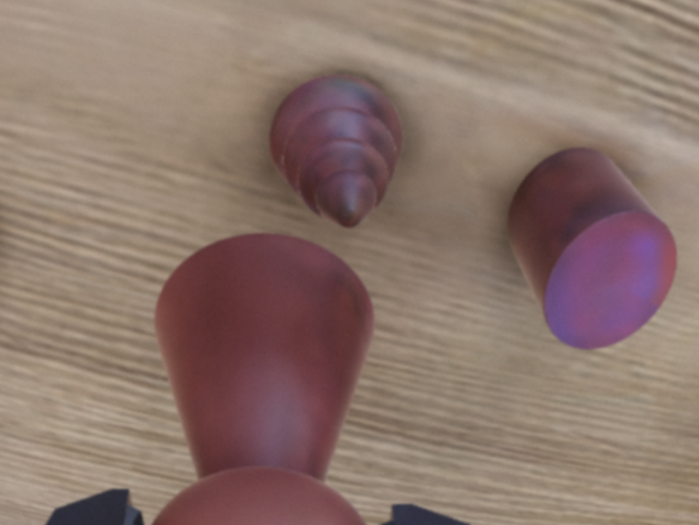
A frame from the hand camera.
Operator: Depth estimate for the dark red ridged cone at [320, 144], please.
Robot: About 178 mm.
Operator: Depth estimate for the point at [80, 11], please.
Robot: About 188 mm.
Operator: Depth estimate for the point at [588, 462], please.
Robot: About 284 mm.
